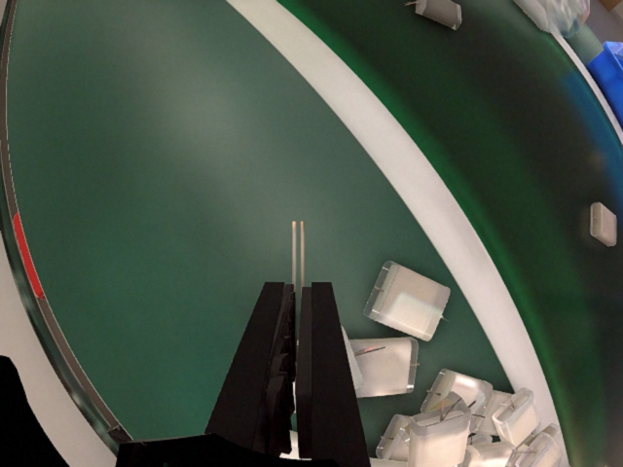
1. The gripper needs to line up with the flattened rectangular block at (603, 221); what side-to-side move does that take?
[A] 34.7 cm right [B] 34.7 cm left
[A] 34.7 cm right
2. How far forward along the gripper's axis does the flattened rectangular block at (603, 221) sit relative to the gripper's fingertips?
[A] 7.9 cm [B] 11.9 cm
[B] 11.9 cm
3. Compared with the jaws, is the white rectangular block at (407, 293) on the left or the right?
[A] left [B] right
[B] right
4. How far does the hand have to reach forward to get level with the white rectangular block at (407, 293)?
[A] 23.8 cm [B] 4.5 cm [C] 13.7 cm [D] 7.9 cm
[D] 7.9 cm
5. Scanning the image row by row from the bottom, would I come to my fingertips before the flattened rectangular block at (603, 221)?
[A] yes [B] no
[A] yes
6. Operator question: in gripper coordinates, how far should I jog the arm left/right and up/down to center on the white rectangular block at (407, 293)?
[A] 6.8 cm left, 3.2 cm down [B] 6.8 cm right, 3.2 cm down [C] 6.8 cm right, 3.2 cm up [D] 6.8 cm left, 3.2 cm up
[B] 6.8 cm right, 3.2 cm down
